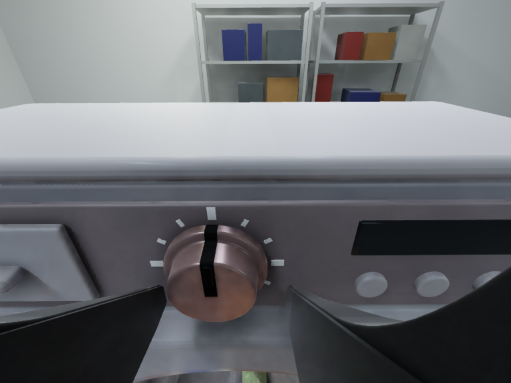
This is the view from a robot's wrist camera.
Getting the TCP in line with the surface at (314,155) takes 0.04 metres to the right and 0.07 metres up.
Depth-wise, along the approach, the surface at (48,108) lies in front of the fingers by 0.12 metres.
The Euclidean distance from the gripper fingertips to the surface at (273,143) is 0.07 metres.
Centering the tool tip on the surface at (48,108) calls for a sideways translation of 0.15 metres to the left.
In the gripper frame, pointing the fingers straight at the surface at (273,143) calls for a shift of 0.02 metres to the right and 0.07 metres up.
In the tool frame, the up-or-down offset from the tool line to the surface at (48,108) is 0.07 metres up.
